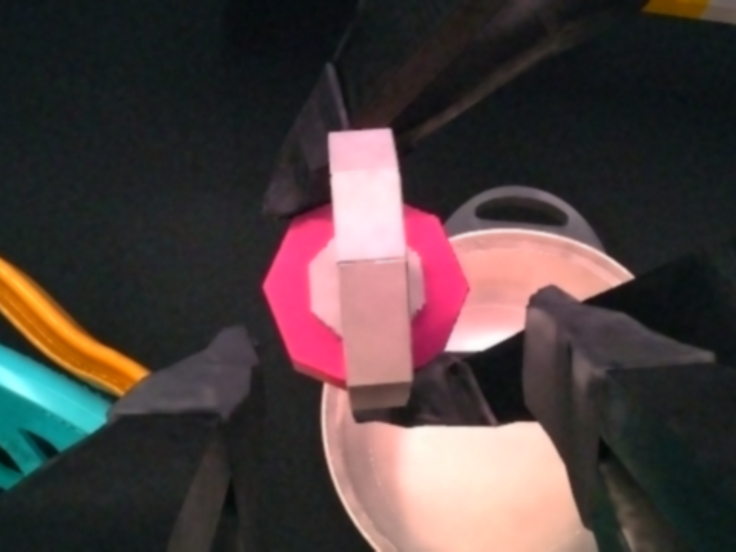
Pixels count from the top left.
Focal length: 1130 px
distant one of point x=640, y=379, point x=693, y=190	Point x=693, y=190
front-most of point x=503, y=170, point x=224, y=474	Point x=224, y=474
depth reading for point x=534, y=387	145 mm
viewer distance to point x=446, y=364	181 mm
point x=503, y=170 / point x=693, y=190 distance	71 mm
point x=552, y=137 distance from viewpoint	425 mm
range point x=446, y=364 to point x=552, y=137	258 mm
